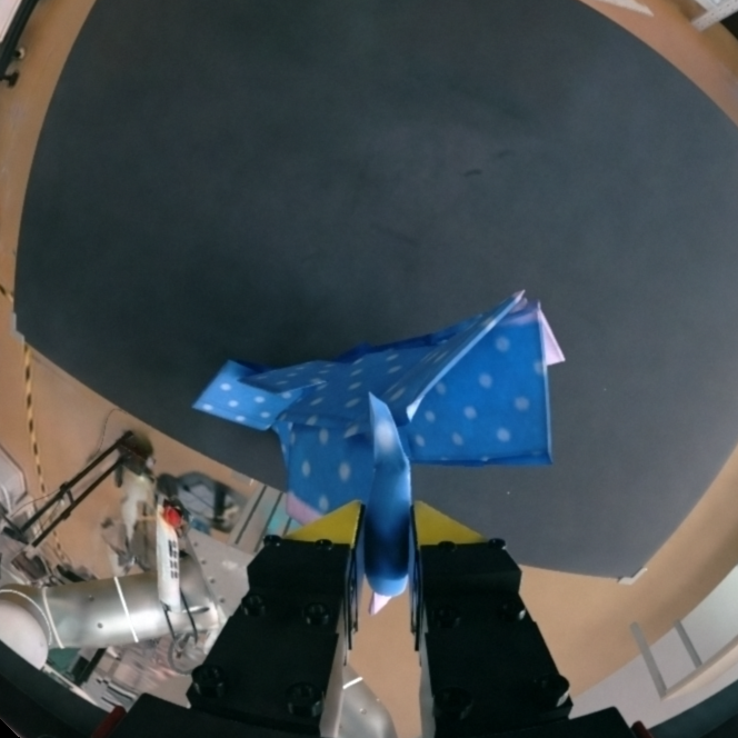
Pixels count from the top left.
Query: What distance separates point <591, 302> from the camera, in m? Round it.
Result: around 0.33 meters
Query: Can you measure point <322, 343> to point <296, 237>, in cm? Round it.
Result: around 11 centimeters
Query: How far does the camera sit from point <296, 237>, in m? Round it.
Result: around 0.33 meters
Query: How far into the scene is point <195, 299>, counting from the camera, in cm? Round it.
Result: around 36 centimeters
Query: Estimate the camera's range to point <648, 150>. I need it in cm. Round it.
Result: around 26 centimeters
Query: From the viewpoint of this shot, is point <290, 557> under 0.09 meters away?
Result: yep
